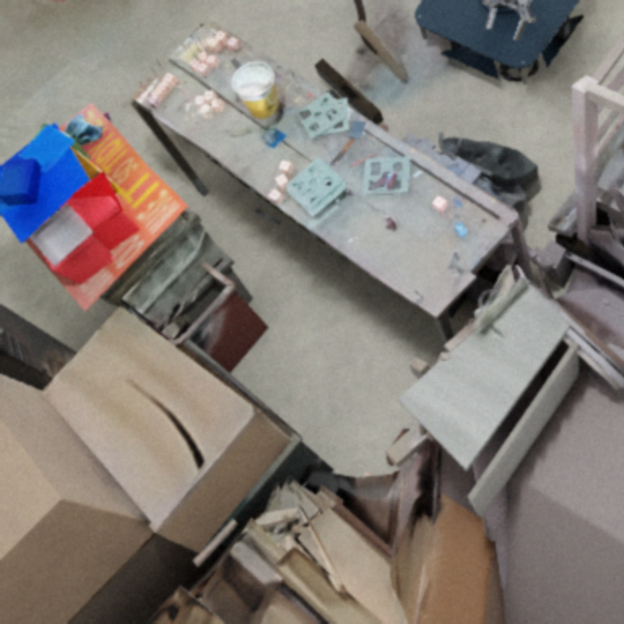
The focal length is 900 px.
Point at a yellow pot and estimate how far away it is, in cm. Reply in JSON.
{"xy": [267, 109], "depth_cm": 280.1}
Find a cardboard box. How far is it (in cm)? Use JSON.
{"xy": [182, 485], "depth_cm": 237.7}
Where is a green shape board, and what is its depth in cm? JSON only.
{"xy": [387, 168], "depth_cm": 268.0}
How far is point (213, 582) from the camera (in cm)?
247.3
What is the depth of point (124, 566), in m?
2.364
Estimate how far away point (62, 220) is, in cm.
250.3
